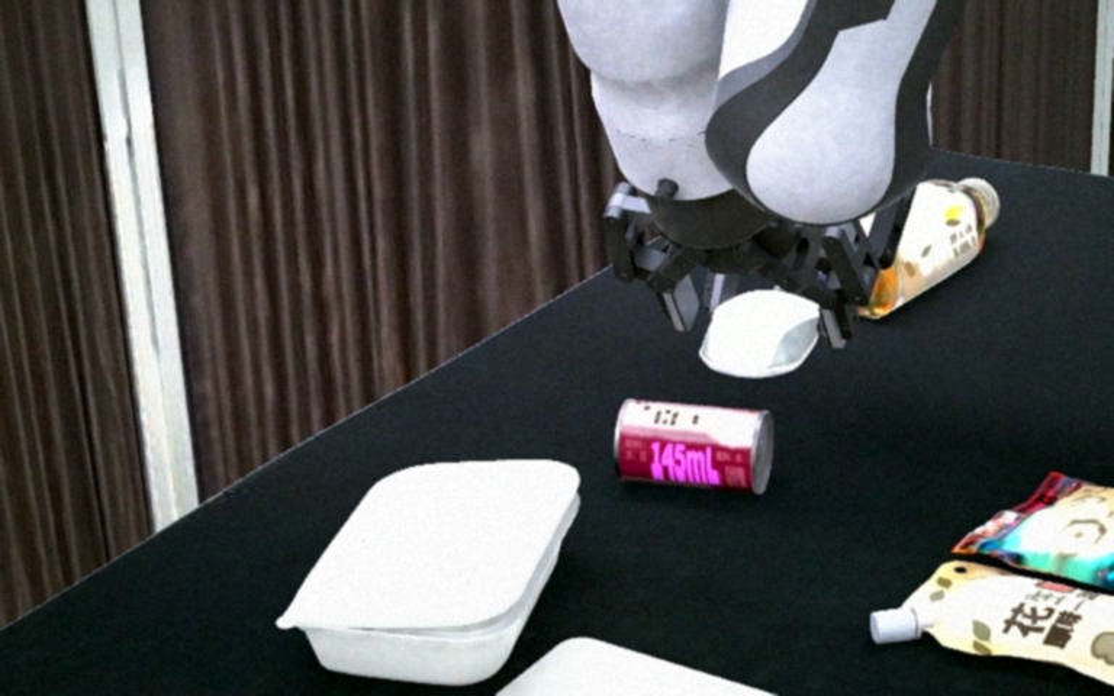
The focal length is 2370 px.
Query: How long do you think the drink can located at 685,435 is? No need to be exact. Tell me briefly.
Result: 0.1 m.
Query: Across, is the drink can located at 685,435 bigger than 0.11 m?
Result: no
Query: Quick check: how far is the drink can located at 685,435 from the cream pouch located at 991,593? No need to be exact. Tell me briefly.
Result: Somewhere around 0.2 m.
